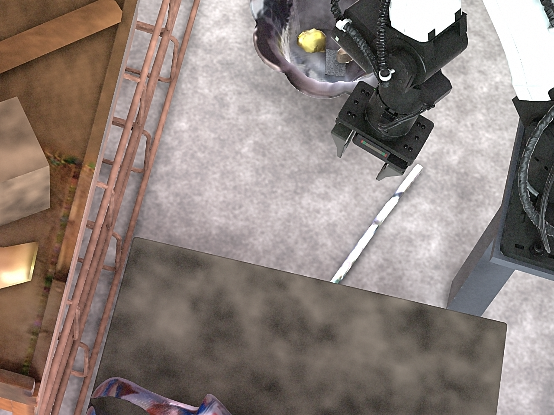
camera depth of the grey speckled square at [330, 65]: 186 cm
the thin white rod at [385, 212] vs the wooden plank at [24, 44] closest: The wooden plank
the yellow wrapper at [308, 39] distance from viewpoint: 185 cm
